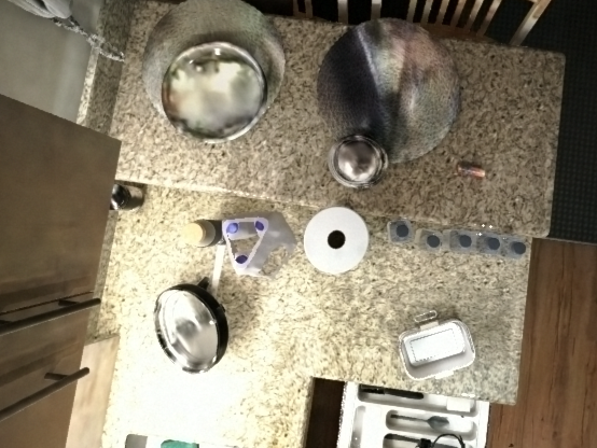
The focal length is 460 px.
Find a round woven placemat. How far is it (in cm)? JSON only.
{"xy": [389, 83], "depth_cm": 122.3}
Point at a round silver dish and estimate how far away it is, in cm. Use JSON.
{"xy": [210, 73], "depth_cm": 122.0}
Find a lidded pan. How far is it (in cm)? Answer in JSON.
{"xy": [183, 339], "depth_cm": 126.2}
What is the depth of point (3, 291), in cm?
52.2
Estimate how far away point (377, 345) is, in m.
1.274
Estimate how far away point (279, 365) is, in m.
1.268
